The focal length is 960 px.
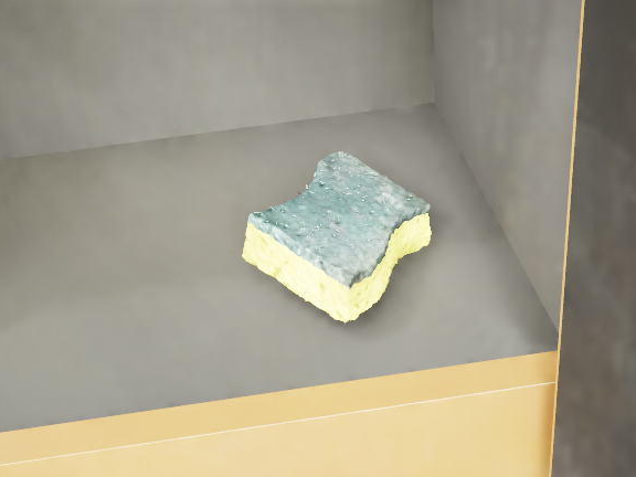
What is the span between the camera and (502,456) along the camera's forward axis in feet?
1.346

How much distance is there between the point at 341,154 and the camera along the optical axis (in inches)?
19.49

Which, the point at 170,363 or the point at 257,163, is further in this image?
the point at 257,163

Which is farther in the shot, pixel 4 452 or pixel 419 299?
pixel 419 299

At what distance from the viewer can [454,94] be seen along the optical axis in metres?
0.558

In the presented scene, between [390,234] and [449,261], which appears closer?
[390,234]

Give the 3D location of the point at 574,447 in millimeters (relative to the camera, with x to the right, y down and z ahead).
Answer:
(97, 79, 366)

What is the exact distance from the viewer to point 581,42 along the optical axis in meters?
0.294

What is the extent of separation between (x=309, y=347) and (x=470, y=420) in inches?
3.04

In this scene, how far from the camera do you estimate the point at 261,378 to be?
16.16 inches

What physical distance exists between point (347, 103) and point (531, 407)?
274 millimetres

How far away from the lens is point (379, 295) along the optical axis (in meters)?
0.429

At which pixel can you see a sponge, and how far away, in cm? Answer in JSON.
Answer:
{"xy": [331, 255], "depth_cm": 41.1}

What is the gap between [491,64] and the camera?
46.7 centimetres

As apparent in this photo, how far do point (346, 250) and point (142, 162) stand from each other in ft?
0.688

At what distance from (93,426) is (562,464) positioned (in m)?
0.189

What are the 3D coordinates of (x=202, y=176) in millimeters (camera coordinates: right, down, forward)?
(-67, -36, 563)

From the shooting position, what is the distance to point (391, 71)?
1.977 feet
